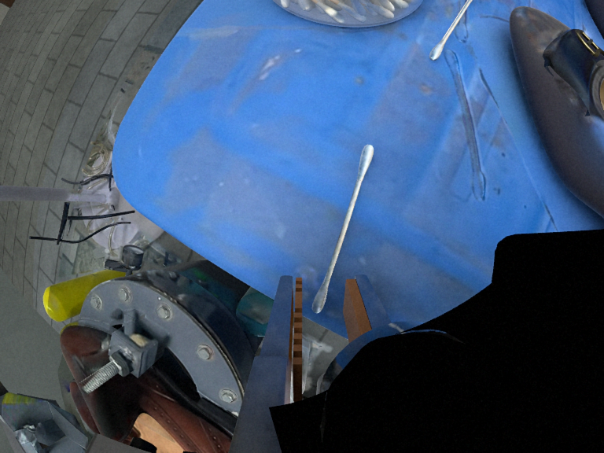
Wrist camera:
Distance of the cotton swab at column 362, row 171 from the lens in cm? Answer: 10.1 centimetres
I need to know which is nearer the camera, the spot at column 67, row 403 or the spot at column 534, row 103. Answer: The spot at column 534, row 103
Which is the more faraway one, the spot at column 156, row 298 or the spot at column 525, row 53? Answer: The spot at column 156, row 298
